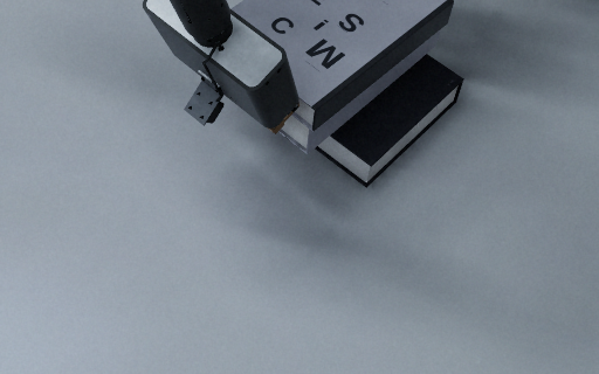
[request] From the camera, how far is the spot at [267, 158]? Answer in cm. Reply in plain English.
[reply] 102.6 centimeters or so.
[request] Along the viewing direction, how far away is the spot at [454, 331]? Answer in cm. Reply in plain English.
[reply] Looks like 92.2 centimeters.
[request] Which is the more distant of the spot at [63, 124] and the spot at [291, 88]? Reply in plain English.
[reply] I think the spot at [63, 124].
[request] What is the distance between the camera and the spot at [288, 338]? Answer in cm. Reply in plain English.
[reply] It's about 90.7 centimeters away.
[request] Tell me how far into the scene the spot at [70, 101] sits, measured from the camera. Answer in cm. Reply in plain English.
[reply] Close to 105.3 centimeters.
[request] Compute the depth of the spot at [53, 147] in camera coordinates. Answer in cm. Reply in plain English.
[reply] The spot at [53, 147] sits about 101.5 centimeters away.
